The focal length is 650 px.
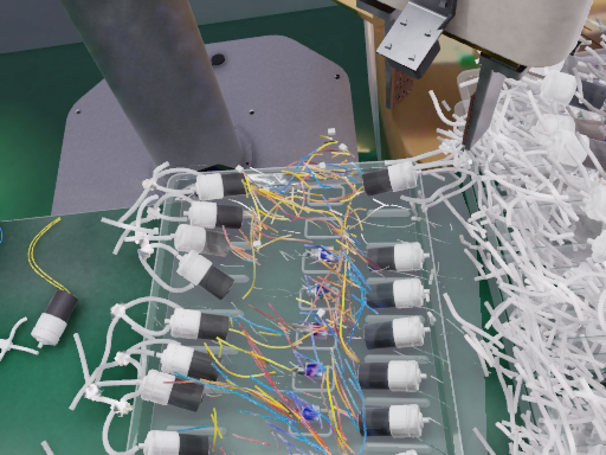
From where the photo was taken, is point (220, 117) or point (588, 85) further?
point (220, 117)

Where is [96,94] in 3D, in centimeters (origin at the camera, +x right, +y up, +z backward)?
(-42.6, 27.4, -134.8)

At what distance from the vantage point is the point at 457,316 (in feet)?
1.674

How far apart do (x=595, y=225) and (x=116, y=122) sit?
0.993 metres

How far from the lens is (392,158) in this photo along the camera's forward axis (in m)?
1.274

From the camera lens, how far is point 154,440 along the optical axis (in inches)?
21.79

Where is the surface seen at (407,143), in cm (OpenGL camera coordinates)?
(19.8, 15.8, -123.6)

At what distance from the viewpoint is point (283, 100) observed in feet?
4.172

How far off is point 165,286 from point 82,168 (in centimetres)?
69.2

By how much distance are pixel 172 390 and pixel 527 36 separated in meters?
0.411

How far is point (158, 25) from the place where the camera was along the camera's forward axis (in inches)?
33.40

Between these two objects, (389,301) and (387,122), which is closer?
(389,301)

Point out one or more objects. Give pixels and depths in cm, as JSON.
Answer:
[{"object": "pump", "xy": [188, 325], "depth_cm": 60.6}, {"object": "cylinder", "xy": [382, 258], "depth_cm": 63.7}]

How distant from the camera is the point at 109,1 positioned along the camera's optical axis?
79.1 cm

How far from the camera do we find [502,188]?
1.746 feet

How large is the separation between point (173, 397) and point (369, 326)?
18.8cm

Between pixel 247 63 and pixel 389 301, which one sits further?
pixel 247 63

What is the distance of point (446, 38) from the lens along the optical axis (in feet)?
3.298
